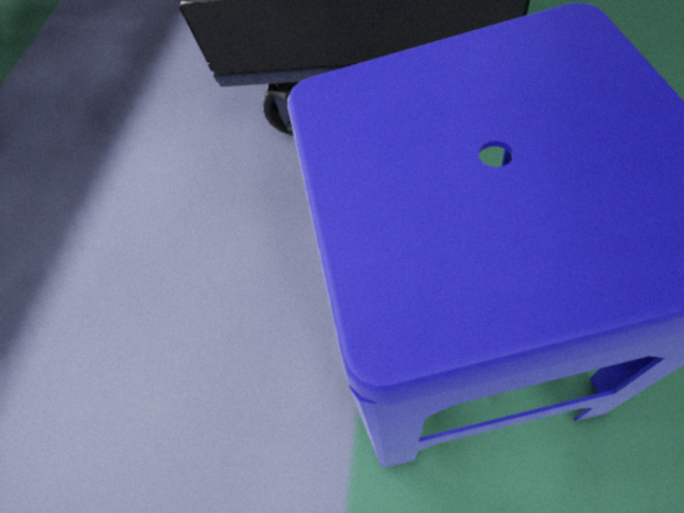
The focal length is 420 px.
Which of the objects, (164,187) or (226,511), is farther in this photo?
(164,187)

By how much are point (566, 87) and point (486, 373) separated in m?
0.244

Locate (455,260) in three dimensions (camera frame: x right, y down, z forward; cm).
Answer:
(7.8, 0.3, 29.0)

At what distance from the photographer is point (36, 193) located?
103.7 cm

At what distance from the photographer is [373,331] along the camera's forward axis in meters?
0.276

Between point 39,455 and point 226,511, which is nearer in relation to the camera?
point 226,511

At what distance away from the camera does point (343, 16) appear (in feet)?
2.075

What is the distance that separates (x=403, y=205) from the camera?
1.041 feet

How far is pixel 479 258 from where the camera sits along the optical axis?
0.944 ft

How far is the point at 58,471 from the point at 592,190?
0.876 m

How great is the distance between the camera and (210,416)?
0.715 m

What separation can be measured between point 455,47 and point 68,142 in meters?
1.097

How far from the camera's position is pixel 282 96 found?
84.0cm

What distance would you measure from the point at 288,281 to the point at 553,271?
1.931 feet

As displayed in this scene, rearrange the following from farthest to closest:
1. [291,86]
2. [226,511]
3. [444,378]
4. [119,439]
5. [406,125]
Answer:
[291,86] > [119,439] > [226,511] > [406,125] > [444,378]

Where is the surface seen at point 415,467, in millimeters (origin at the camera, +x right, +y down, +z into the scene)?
(109, 314, 630)

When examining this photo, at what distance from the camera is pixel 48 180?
3.458 ft
